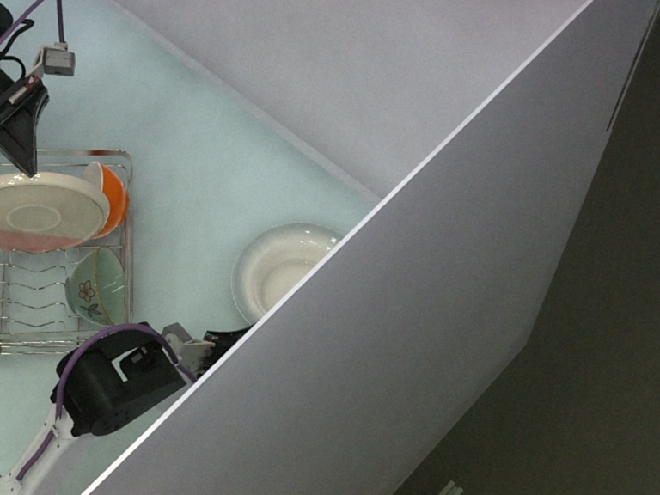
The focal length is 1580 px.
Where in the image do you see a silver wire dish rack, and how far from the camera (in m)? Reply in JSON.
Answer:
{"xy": [67, 333], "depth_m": 2.171}

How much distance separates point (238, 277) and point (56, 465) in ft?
1.693

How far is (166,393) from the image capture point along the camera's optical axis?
1859 mm

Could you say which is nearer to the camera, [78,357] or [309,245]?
[78,357]

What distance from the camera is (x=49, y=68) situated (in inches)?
83.78

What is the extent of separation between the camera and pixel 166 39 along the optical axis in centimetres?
258.2

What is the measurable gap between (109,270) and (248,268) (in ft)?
0.672

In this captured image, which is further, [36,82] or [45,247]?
[45,247]

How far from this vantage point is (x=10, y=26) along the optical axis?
2.089 meters

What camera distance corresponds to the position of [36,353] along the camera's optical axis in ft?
7.358

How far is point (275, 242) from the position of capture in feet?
7.762

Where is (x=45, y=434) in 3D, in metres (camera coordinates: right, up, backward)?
(-0.341, -0.224, -1.887)

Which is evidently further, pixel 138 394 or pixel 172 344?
pixel 172 344

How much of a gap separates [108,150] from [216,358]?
1.227ft

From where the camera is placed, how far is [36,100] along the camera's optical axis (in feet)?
6.984

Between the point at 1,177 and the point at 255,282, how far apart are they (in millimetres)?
426

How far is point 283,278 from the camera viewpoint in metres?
2.371

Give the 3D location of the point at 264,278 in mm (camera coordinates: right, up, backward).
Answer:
(-99, -46, -2363)
